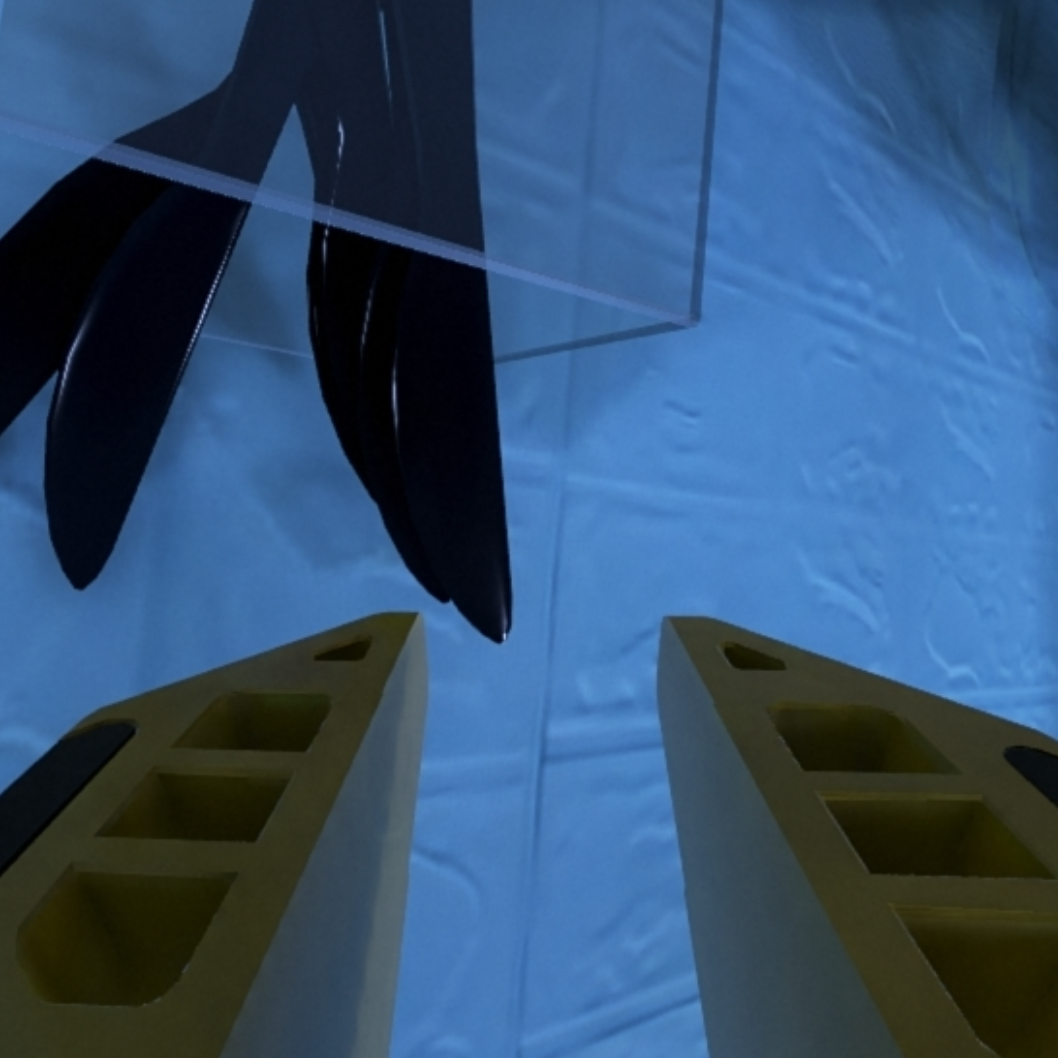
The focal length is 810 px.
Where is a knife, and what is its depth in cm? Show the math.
Position in the image: (442, 394)
Edges: (395, 451), (499, 443)
Apparent size = √((499 − 395)² + (451 − 443)²) = 104 px
Real size ≈ 1.7 cm
Depth = focal length × real size / apparent size = 810 × 1.7 / 104 = 13.2 cm
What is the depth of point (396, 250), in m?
0.12
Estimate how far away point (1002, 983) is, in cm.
5.0
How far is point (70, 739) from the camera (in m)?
0.07
